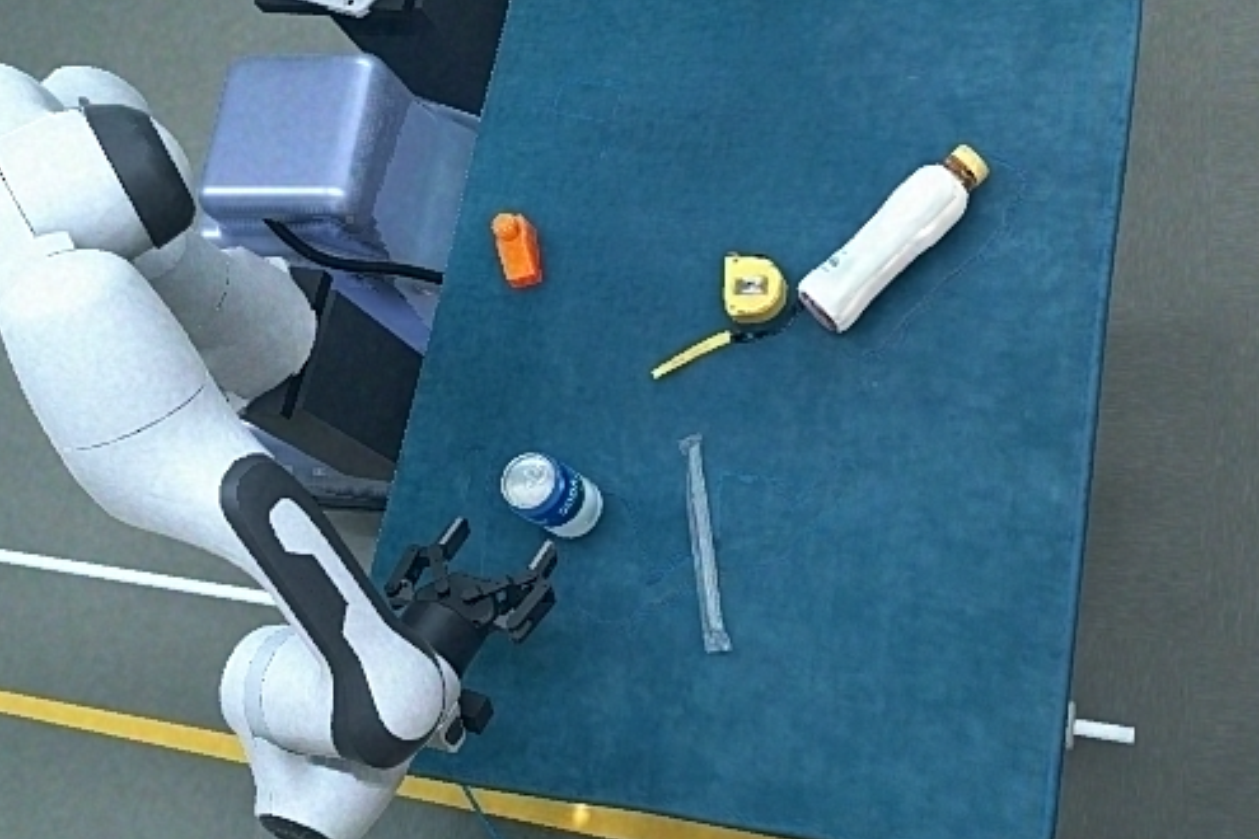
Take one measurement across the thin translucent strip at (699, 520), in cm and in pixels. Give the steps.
True size ≈ 21.7 cm
Edge pixels: (688, 437), (718, 650)
Size in the image = √((718 − 688)² + (650 − 437)²) = 215 px
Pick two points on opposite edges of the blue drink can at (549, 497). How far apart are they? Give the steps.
True size ≈ 6.3 cm
Edge pixels: (536, 523), (566, 465)
Size in the image = √((566 − 536)² + (523 − 465)²) = 65 px
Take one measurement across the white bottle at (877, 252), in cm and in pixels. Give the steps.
True size ≈ 21.0 cm
Edge pixels: (813, 315), (966, 166)
Size in the image = √((966 − 813)² + (315 − 166)²) = 214 px
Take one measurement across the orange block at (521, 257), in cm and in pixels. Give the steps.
True size ≈ 7.6 cm
Edge pixels: (510, 214), (528, 284)
Size in the image = √((528 − 510)² + (284 − 214)²) = 72 px
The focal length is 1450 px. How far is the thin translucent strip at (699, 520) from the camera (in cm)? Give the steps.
Depth = focal length × true size ÷ size in the image = 1450 × 21.7 ÷ 215 = 146.3 cm
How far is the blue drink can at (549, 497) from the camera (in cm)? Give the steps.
Depth = focal length × true size ÷ size in the image = 1450 × 6.3 ÷ 65 = 140.5 cm
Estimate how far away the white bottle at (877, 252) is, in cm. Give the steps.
Depth = focal length × true size ÷ size in the image = 1450 × 21.0 ÷ 214 = 142.3 cm
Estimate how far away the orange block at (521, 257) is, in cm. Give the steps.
Depth = focal length × true size ÷ size in the image = 1450 × 7.6 ÷ 72 = 153.1 cm
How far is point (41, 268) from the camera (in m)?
0.93
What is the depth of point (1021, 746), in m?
1.29
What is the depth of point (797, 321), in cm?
146.4
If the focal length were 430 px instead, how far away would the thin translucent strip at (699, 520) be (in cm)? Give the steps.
Depth = focal length × true size ÷ size in the image = 430 × 21.7 ÷ 215 = 43.4 cm
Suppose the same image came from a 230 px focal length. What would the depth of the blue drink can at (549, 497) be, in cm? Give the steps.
Depth = focal length × true size ÷ size in the image = 230 × 6.3 ÷ 65 = 22.3 cm
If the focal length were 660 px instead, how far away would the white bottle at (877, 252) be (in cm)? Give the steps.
Depth = focal length × true size ÷ size in the image = 660 × 21.0 ÷ 214 = 64.8 cm
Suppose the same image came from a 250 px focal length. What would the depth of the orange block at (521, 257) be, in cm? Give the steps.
Depth = focal length × true size ÷ size in the image = 250 × 7.6 ÷ 72 = 26.4 cm
